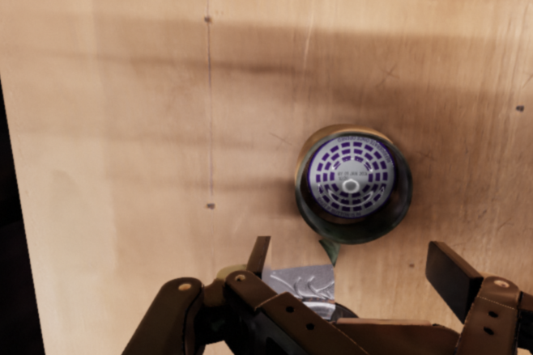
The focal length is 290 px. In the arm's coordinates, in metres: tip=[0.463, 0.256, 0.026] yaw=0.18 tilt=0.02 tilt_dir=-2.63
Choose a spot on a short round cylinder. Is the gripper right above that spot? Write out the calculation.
Short round cylinder: pixel (391, 214)
Going straight down, the gripper lands at: (334, 213)
Gap right in the picture ≈ 0.041 m
Gap up in the picture ≈ 0.003 m
Picture right, in the arm's axes = (cos(yaw), sin(yaw)) = (cos(0.18), sin(0.18)) = (0.984, 0.179)
Picture up, in the arm's axes = (-sin(yaw), cos(yaw)) = (-0.179, 0.984)
Move = gap right × picture right + gap up × picture up = 0.041 × (0.984, 0.179) + 0.003 × (-0.179, 0.984) = (0.040, 0.010) m
New position = tip + move = (0.463, 0.256) + (0.040, 0.010) = (0.503, 0.266) m
Distance to move = √(0.040² + 0.010²) = 0.041 m
Lined up (within 0.02 m)? 0.041 ≥ 0.02, so no
